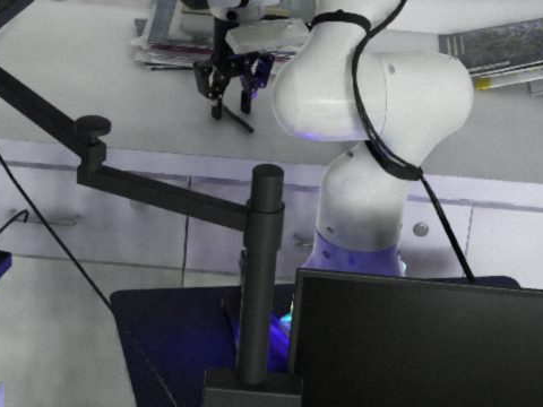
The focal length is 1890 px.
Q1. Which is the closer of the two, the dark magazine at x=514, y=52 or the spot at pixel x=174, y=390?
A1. The spot at pixel x=174, y=390 sits closer.

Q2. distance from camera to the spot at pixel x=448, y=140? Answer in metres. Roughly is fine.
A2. About 3.1 m.

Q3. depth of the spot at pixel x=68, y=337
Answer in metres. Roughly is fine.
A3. I'd say 3.1 m.

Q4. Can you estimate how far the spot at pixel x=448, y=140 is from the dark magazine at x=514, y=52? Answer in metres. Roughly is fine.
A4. They're about 0.3 m apart.

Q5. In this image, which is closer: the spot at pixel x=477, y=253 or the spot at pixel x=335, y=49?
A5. The spot at pixel x=335, y=49 sits closer.

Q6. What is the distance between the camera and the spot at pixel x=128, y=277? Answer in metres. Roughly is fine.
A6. Estimated at 3.0 m.

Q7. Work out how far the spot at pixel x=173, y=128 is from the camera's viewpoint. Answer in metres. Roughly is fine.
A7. It's roughly 3.0 m from the lens.

